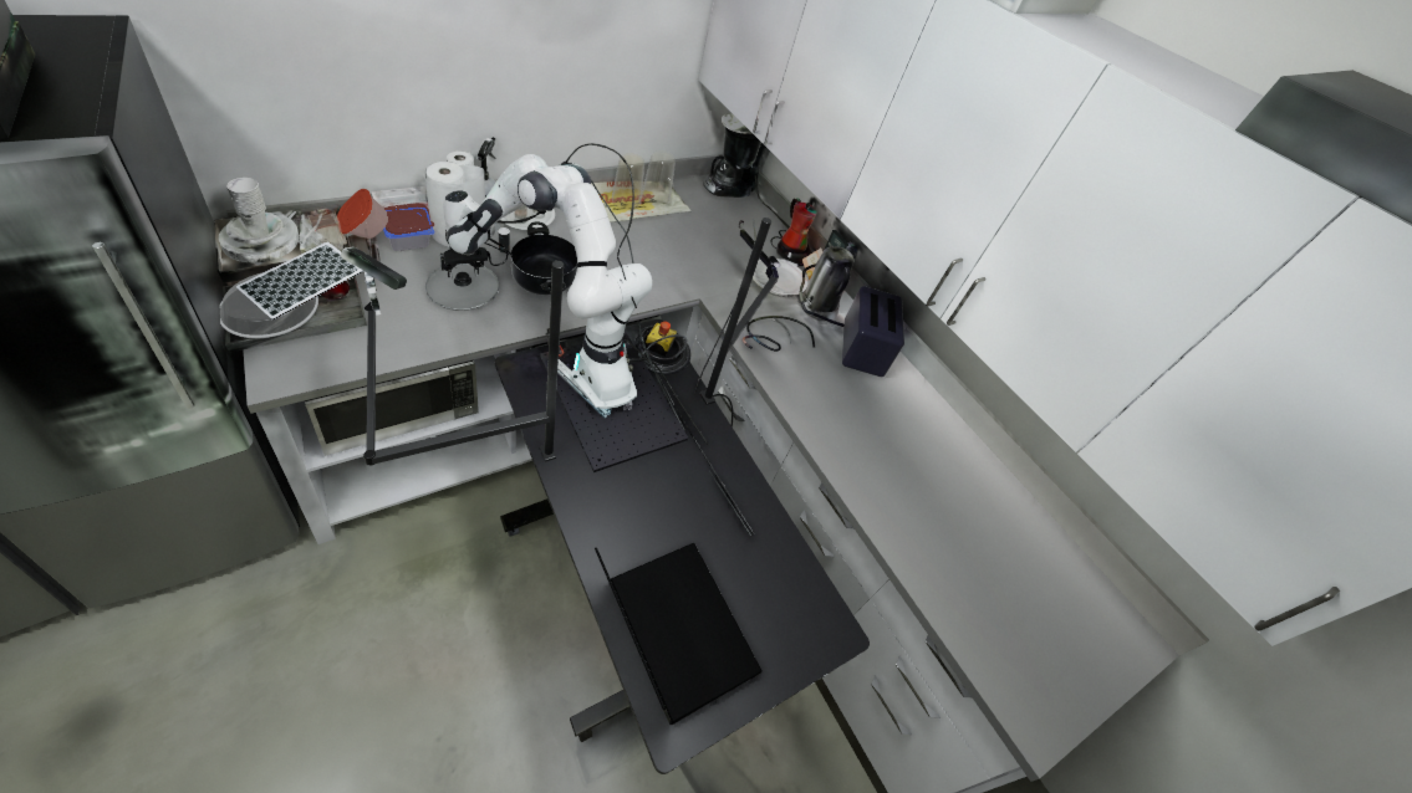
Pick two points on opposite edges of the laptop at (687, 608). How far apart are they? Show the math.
True span ≈ 24.3 cm
Edges: (632, 637), (720, 592)
Span in the image = sqrt((720 - 632)^2 + (637 - 592)^2) = 99 px
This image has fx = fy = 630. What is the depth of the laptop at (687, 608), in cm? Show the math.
Depth = focal length * true span / span in the image = 630 * 24.3 / 99 = 154.6 cm
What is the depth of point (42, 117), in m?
1.31
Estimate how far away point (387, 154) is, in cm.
228.3
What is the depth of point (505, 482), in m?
2.72
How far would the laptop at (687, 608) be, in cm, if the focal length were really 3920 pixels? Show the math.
Depth = focal length * true span / span in the image = 3920 * 24.3 / 99 = 962.2 cm
